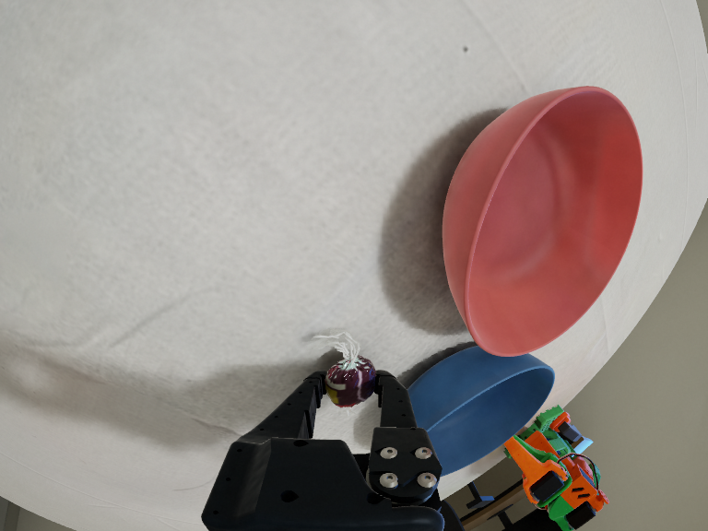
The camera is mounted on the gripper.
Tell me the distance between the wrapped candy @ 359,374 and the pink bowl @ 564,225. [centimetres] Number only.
14.6
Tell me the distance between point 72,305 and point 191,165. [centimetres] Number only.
9.1
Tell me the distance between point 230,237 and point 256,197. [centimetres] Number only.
1.9
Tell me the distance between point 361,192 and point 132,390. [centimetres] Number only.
16.1
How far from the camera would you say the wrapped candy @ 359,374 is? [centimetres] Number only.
14.0
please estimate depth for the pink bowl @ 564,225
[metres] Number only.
0.155
